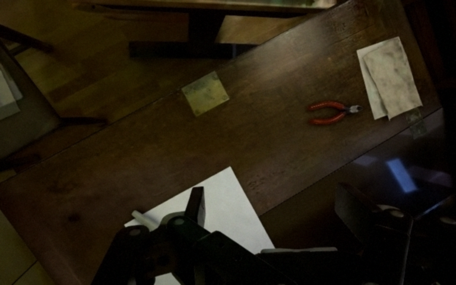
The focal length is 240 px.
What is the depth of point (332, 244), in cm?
58.6
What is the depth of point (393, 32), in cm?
55.6
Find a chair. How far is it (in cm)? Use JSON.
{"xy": [35, 108], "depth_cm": 75.5}
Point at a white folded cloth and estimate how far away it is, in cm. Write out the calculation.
Position in the image: (377, 66)
Edge pixels: (376, 43), (399, 113)
Size in pixels = √((399 − 376)² + (113 − 43)²) = 74 px
True size ≈ 17.0 cm
Depth = focal length × true size / size in pixels = 240 × 17.0 / 74 = 55.1 cm
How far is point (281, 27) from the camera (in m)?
1.314
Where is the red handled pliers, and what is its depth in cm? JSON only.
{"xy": [339, 116], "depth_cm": 54.4}
